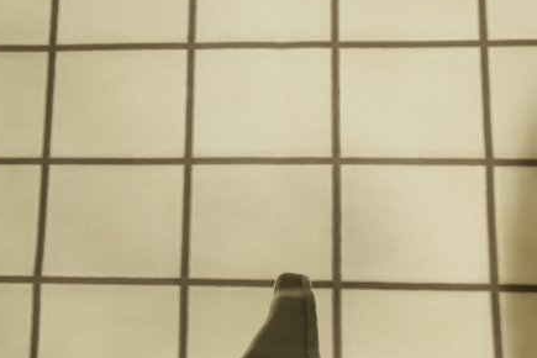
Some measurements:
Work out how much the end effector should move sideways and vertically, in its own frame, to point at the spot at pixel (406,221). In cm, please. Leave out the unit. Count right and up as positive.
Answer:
(0.6, -1.1)
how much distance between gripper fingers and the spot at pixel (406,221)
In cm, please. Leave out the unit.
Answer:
7.6
